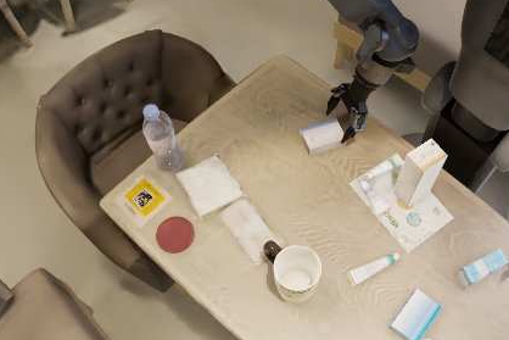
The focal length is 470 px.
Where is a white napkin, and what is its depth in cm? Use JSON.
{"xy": [222, 189], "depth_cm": 108.5}
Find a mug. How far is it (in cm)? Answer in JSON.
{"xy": [287, 263], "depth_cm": 97.7}
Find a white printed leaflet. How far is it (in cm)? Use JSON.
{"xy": [426, 212], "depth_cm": 109.7}
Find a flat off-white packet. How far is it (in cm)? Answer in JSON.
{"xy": [252, 224], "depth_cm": 105.0}
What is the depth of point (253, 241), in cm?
103.5
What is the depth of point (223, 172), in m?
1.10
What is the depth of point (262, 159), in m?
1.13
